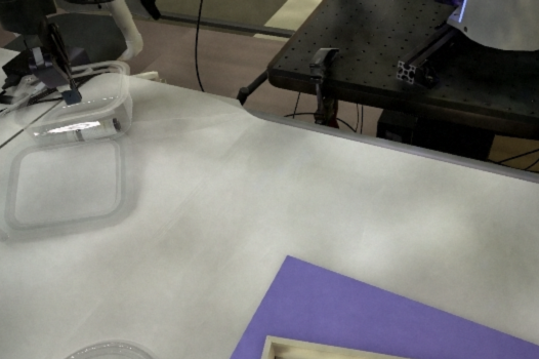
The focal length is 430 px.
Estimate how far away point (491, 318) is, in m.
0.433
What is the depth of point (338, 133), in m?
0.652
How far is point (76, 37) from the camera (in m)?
1.624
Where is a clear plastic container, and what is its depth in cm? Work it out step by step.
Pixel: (92, 156)
Endpoints: (10, 151), (132, 151)
Apparent size = 132 − 10 = 122 px
True size ≈ 16.8 cm
Distance = focal length × true size ÷ apparent size = 430 × 16.8 ÷ 122 = 59.2 cm
